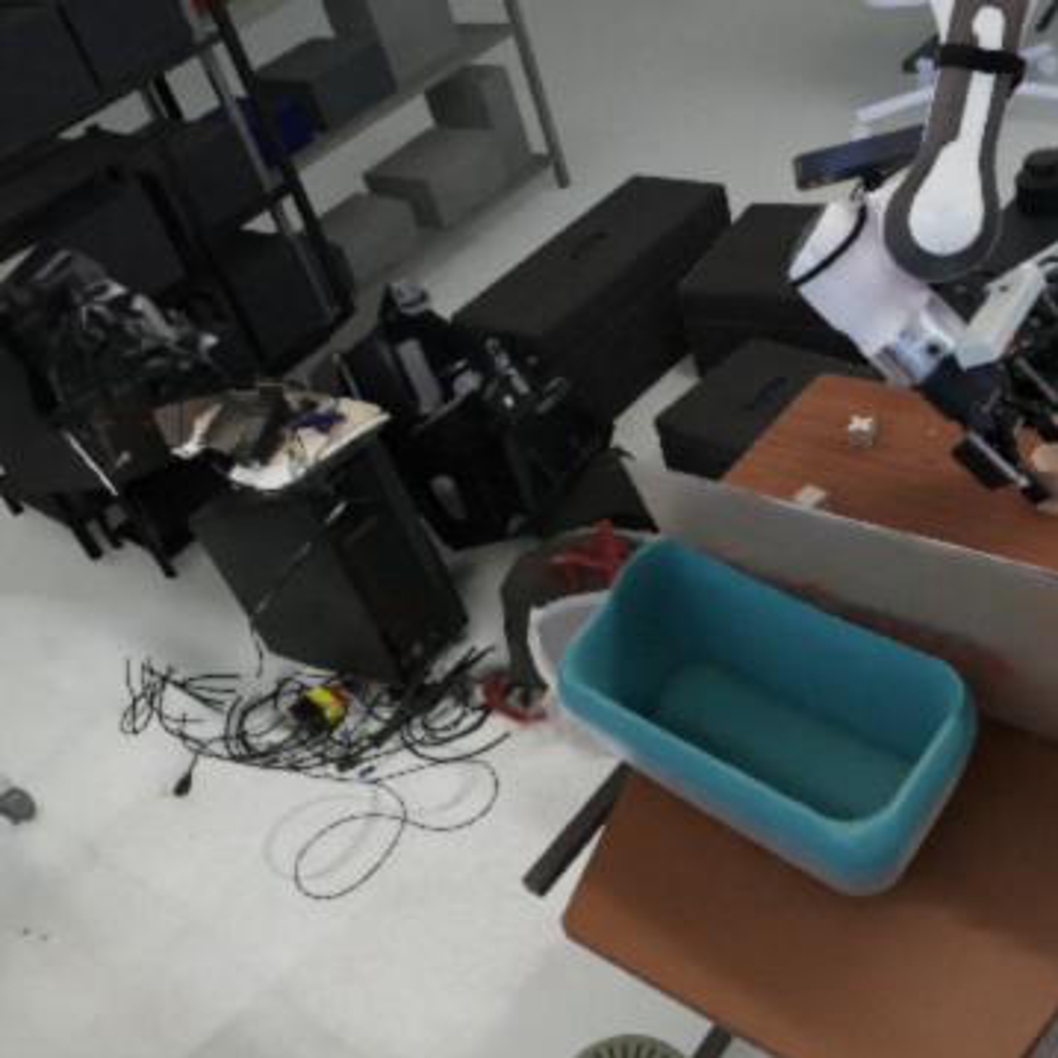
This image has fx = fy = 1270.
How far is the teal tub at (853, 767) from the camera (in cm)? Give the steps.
Actual size ≈ 22.4 cm
Opposite edges: (704, 812), (822, 613)
Size in the image = sqrt((822 - 704)^2 + (812 - 613)^2) = 231 px
Distance from the camera = focal length * actual size / size in the image = 1270 * 22.4 / 231 = 123.2 cm
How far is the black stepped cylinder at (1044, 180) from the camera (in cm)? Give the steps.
Actual size ≈ 9.5 cm
Opposite edges: (1044, 147), (1044, 217)
Size in the image = 217 - 147 = 70 px
Distance from the camera = focal length * actual size / size in the image = 1270 * 9.5 / 70 = 172.4 cm
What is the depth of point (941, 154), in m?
1.091
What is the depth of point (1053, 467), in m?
1.274
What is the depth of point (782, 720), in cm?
135.3
